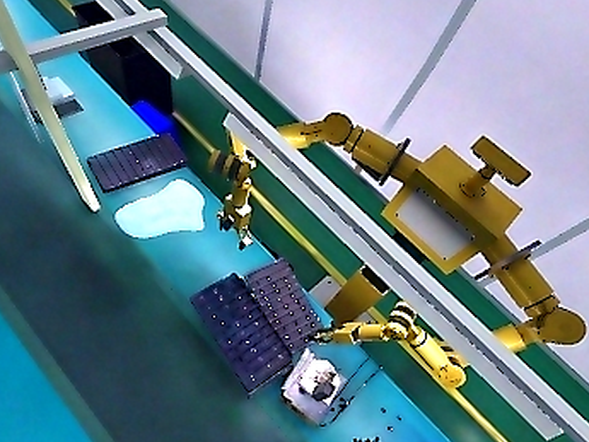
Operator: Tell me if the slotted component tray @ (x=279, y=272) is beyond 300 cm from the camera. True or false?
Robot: false
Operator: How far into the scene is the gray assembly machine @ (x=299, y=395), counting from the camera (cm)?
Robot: 118
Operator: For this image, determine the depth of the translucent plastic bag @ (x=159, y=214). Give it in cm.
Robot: 148
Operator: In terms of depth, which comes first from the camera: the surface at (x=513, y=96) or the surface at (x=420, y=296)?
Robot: surface at (x=420, y=296)
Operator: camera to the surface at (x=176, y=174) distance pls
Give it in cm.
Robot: 164
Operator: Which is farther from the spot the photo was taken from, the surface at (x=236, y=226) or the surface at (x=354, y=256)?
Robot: surface at (x=354, y=256)
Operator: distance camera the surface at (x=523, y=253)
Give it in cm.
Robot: 102
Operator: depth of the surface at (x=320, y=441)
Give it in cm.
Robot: 118
